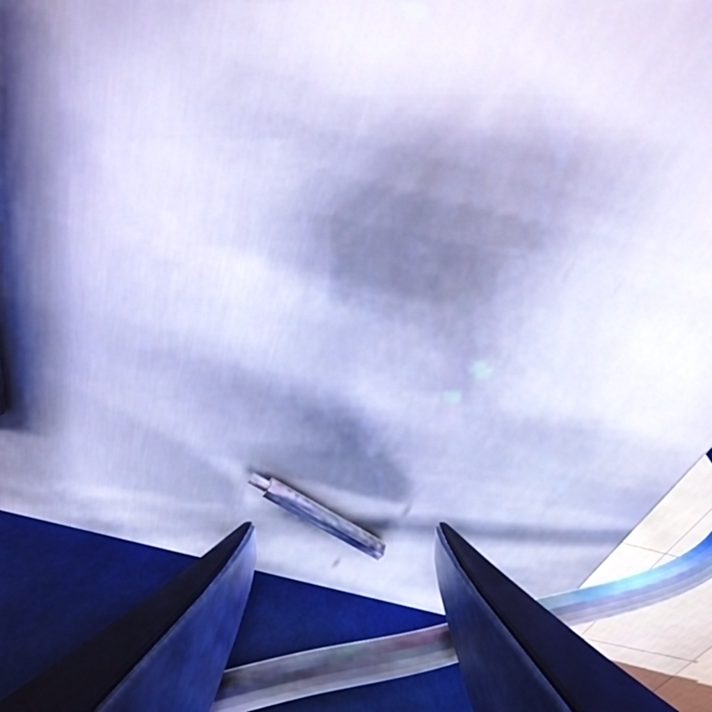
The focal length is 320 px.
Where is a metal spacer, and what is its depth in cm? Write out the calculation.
Position in the image: (336, 529)
Endpoints: (249, 477), (383, 553)
Span in the image = sqrt((383 - 249)**2 + (553 - 477)**2) = 154 px
Actual span ~ 4.8 cm
Depth = focal length * actual span / span in the image = 320 * 4.8 / 154 = 10.0 cm
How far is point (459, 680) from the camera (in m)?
0.101
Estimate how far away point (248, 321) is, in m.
0.076
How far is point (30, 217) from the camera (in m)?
0.067
